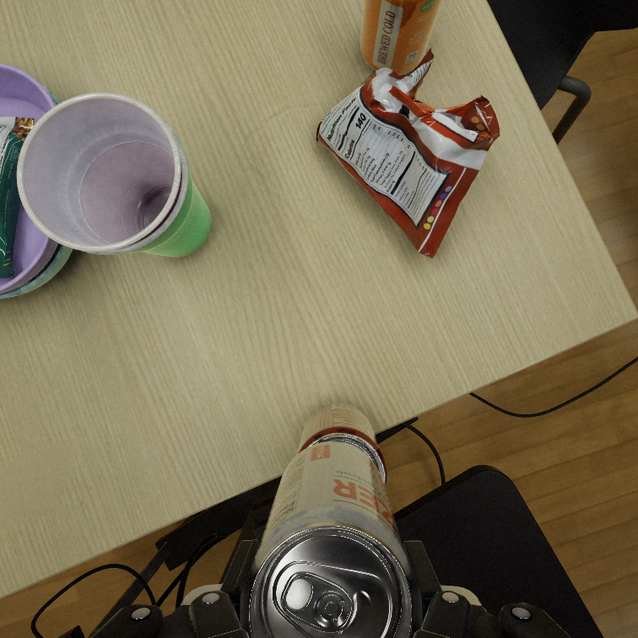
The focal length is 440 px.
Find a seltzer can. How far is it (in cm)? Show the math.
Position in the image: (312, 554)
Endpoints: (253, 561), (408, 561)
Size in pixels = 408 − 253 = 155 px
Actual size ≈ 5.3 cm
Distance from the camera = focal length × actual size ÷ size in pixels = 440 × 5.3 ÷ 155 = 15.0 cm
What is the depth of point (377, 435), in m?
0.975
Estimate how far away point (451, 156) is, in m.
0.306
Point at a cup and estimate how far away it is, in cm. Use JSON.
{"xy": [102, 175], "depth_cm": 31.1}
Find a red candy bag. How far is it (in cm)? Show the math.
Position in the image: (374, 125)
Endpoints: (364, 79), (467, 191)
Size in pixels = √((467 − 364)² + (191 − 79)²) = 152 px
Actual size ≈ 11.6 cm
Distance from the camera = focal length × actual size ÷ size in pixels = 440 × 11.6 ÷ 152 = 33.6 cm
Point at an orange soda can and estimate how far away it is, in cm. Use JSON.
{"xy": [395, 18], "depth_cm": 31.4}
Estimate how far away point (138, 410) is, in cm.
36.7
